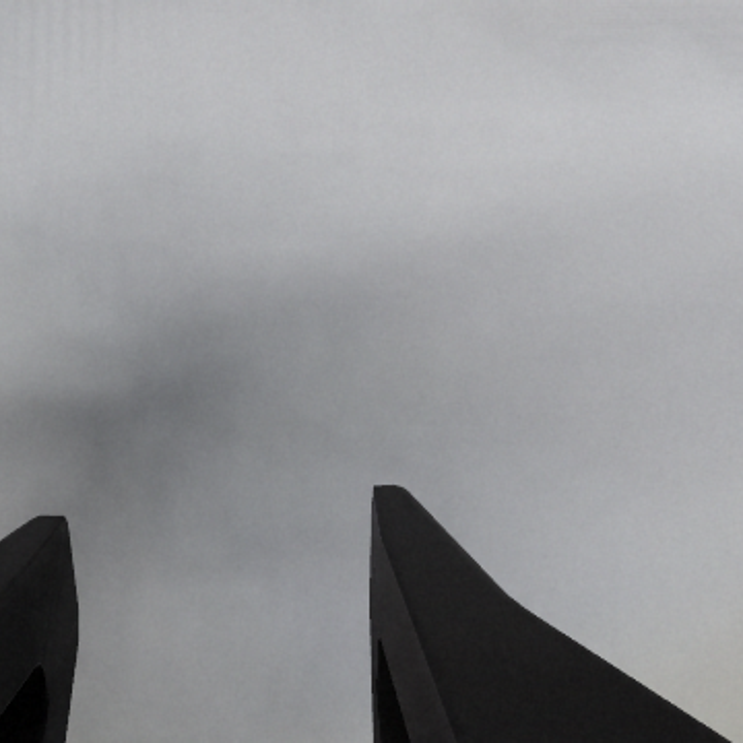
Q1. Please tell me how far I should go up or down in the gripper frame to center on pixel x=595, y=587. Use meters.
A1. Down by 0.046 meters

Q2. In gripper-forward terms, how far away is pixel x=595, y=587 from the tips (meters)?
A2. Around 0.051 meters

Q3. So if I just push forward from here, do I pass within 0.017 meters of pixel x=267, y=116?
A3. No

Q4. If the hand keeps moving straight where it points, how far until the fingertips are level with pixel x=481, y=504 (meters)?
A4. Around 0.052 meters

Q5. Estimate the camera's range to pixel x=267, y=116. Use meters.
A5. Around 0.142 meters

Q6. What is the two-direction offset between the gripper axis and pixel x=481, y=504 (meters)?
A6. Right by 0.033 meters / down by 0.032 meters

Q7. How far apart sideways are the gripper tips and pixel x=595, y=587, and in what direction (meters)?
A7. Right by 0.051 meters

